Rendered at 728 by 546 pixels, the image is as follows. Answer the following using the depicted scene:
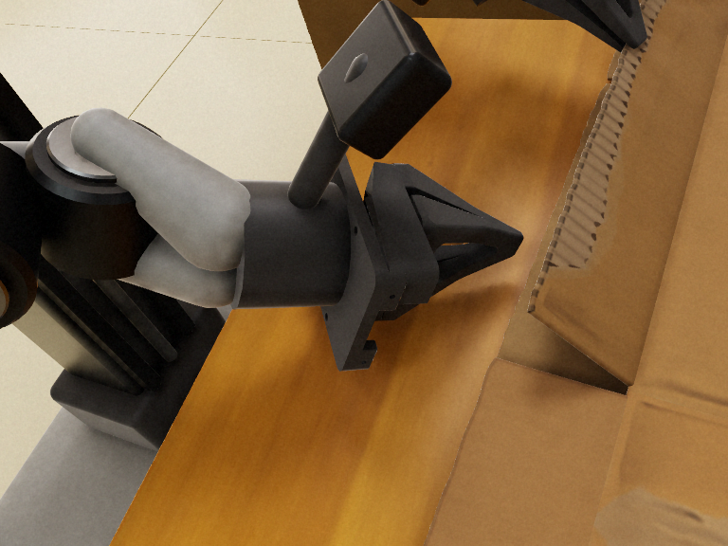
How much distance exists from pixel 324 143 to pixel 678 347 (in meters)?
0.183

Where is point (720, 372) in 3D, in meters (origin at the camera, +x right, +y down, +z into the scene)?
(0.155, 0.043, 0.293)

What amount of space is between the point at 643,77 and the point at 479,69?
0.130 m

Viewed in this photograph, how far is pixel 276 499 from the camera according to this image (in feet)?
1.042

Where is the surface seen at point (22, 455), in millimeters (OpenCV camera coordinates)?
(-518, 277, 1027)

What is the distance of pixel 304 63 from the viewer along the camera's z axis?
147.1 cm

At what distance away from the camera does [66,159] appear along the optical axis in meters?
0.264

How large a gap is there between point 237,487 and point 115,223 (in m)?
0.140

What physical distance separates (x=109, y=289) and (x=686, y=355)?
0.479 meters

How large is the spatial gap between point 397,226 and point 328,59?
35.20 inches

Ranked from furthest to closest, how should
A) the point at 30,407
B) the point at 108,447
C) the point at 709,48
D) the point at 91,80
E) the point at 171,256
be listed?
the point at 91,80
the point at 30,407
the point at 108,447
the point at 709,48
the point at 171,256

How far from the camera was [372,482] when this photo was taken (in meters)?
0.312

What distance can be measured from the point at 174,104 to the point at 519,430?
1352 millimetres

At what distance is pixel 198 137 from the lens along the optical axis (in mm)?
1396

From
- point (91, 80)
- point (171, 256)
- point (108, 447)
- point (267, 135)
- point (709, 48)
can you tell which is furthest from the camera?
point (91, 80)

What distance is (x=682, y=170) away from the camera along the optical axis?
35.8cm

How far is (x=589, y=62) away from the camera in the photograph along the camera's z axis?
0.451 meters

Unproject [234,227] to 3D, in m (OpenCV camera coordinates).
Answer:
(-0.051, -0.018, 0.268)

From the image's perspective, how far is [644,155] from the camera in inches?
13.72

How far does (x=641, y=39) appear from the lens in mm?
372

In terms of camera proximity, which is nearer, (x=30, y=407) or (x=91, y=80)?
(x=30, y=407)

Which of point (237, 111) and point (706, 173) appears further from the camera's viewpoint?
point (237, 111)

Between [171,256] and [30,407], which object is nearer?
[171,256]
